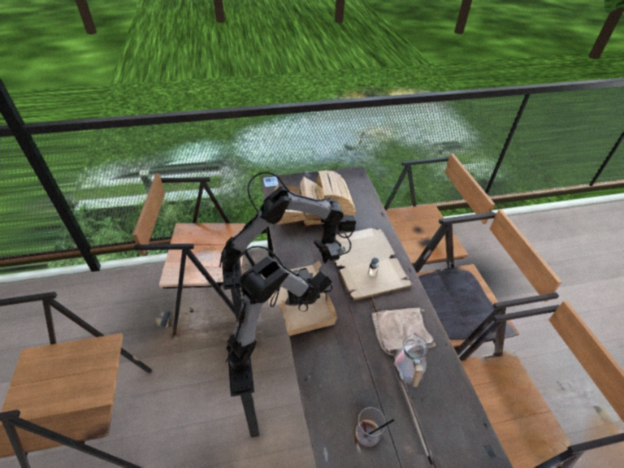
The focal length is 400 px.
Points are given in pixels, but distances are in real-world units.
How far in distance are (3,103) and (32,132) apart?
160 millimetres

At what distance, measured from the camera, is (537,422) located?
154.6 centimetres

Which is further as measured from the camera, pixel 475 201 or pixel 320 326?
pixel 475 201

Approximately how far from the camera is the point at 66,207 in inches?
86.51

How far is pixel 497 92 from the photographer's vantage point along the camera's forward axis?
225.5 cm

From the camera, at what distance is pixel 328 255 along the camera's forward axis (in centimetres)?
162.4

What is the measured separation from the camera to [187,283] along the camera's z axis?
198.9 centimetres

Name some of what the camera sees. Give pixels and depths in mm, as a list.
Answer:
- wooden chair [192,242]: 2191 mm

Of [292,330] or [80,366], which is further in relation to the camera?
[80,366]

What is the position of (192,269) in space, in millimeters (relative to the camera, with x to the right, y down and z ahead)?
(-616, 183, 2053)

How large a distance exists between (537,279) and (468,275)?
415 mm

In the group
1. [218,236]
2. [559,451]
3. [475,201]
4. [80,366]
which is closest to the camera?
[559,451]

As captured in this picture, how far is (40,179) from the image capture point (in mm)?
2037

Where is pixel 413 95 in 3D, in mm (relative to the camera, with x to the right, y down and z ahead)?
(559, -760, 2178)

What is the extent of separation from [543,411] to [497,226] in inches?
32.12

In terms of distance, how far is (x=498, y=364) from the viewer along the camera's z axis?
5.628ft

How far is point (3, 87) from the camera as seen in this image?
1.738m

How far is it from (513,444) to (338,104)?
171.0 cm
